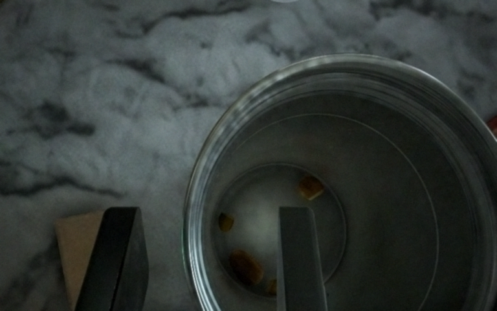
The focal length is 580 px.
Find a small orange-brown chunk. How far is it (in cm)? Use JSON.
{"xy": [313, 190], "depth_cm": 26.8}
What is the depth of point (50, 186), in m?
0.262
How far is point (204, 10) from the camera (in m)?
0.281
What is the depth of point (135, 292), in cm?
11.3
